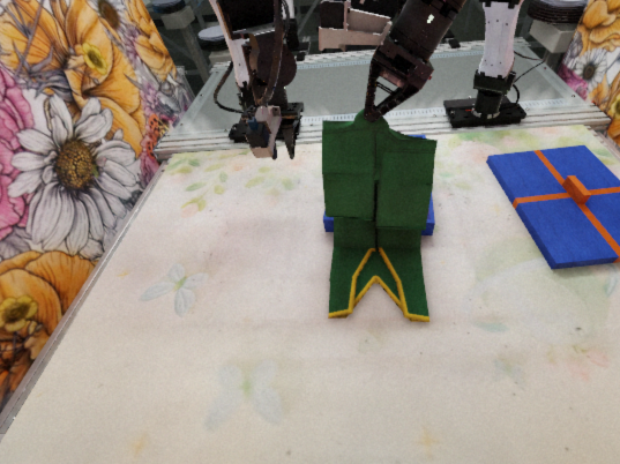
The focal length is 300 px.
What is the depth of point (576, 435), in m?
0.367
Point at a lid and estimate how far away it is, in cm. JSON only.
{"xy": [551, 207], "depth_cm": 57.9}
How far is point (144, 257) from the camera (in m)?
0.599
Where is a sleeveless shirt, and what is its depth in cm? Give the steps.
Pixel: (376, 207)
Edges: (325, 213), (426, 217)
Size in the image = sqrt((426 - 325)^2 + (217 - 213)^2) = 101 px
Physical size ≈ 16.3 cm
Depth = focal length * physical size / size in the image = 300 * 16.3 / 101 = 48.4 cm
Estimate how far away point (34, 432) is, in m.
0.413
